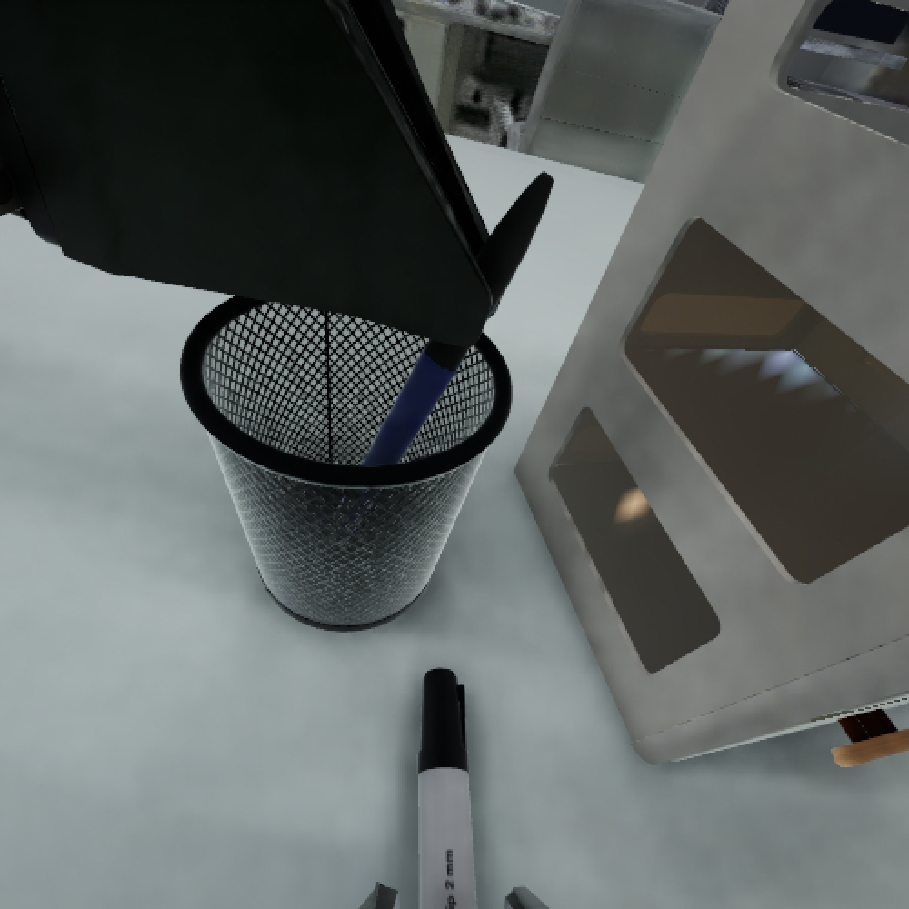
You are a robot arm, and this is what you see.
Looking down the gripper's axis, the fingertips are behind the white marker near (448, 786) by 0.04 m.
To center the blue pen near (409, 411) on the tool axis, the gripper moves 0.01 m to the left and 0.09 m up.
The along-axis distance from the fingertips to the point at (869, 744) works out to 0.04 m.
